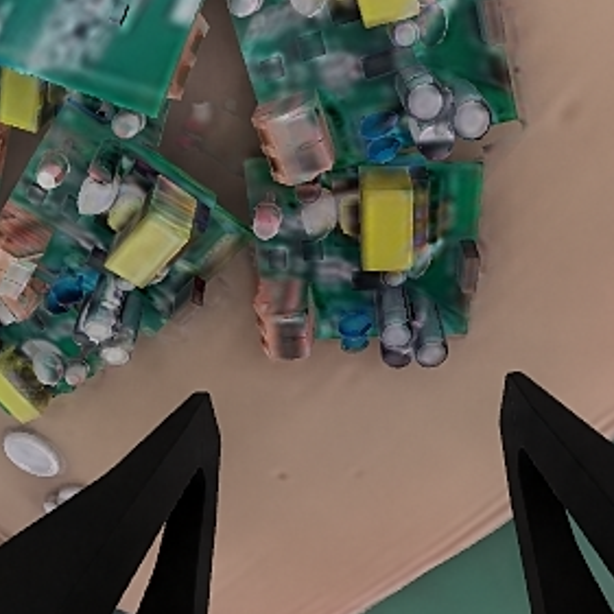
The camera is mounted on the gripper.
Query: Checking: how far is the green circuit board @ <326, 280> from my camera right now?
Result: Depth: 0.133 m.
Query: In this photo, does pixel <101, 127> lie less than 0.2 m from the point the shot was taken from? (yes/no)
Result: yes
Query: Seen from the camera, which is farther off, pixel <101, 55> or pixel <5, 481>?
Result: Pixel <5, 481> sits farther back.
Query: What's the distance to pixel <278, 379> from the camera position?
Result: Estimated at 0.156 m.
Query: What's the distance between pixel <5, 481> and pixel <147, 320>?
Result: Around 0.110 m.
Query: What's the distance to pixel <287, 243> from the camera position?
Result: Looks like 0.128 m.
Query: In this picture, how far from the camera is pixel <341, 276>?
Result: That's 0.132 m.
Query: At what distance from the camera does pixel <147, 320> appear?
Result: Pixel <147, 320> sits about 0.143 m away.
